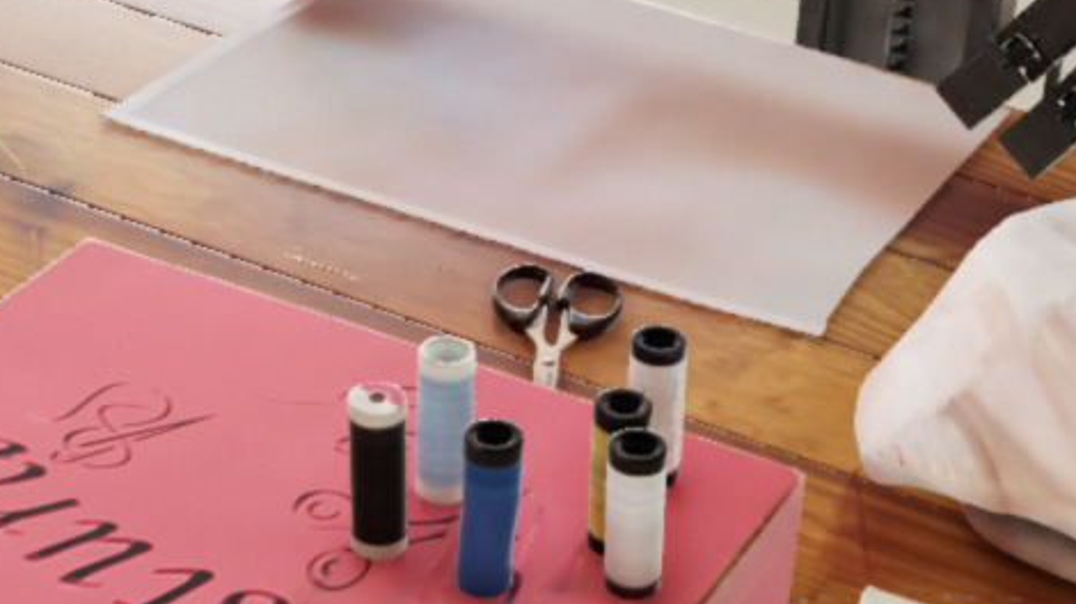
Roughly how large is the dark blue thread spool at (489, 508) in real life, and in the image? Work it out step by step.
True size ≈ 6.0 cm
Opposite edges: (485, 598), (494, 418)
Size in the image = √((494 − 485)² + (598 − 418)²) = 180 px
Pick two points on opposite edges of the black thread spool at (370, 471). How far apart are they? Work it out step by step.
True size ≈ 1.8 cm
Opposite edges: (350, 471), (407, 471)
Size in the image = 407 − 350 = 57 px
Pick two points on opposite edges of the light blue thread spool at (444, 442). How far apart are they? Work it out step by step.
True size ≈ 5.8 cm
Opposite edges: (443, 505), (447, 336)
Size in the image = √((447 − 443)² + (505 − 336)²) = 169 px
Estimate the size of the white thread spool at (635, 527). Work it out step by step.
True size ≈ 5.8 cm
Opposite edges: (633, 601), (638, 427)
Size in the image = √((638 − 633)² + (601 − 427)²) = 174 px
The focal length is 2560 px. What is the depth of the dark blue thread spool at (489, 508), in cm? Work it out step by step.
Depth = focal length × true size ÷ size in the image = 2560 × 6.0 ÷ 180 = 85.3 cm
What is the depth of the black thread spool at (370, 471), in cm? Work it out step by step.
Depth = focal length × true size ÷ size in the image = 2560 × 1.8 ÷ 57 = 80.8 cm
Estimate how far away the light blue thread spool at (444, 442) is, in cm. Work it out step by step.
Depth = focal length × true size ÷ size in the image = 2560 × 5.8 ÷ 169 = 87.9 cm
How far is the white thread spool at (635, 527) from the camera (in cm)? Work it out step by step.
Depth = focal length × true size ÷ size in the image = 2560 × 5.8 ÷ 174 = 85.3 cm
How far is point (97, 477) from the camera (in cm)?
84.9
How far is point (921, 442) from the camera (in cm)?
101.4
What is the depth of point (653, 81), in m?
1.363
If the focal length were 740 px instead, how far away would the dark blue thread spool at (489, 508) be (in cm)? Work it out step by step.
Depth = focal length × true size ÷ size in the image = 740 × 6.0 ÷ 180 = 24.7 cm
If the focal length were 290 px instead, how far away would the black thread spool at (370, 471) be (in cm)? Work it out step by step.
Depth = focal length × true size ÷ size in the image = 290 × 1.8 ÷ 57 = 9.2 cm
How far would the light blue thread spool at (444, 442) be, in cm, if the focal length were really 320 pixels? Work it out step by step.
Depth = focal length × true size ÷ size in the image = 320 × 5.8 ÷ 169 = 11.0 cm
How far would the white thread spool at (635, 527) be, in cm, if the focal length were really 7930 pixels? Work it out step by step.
Depth = focal length × true size ÷ size in the image = 7930 × 5.8 ÷ 174 = 264.3 cm
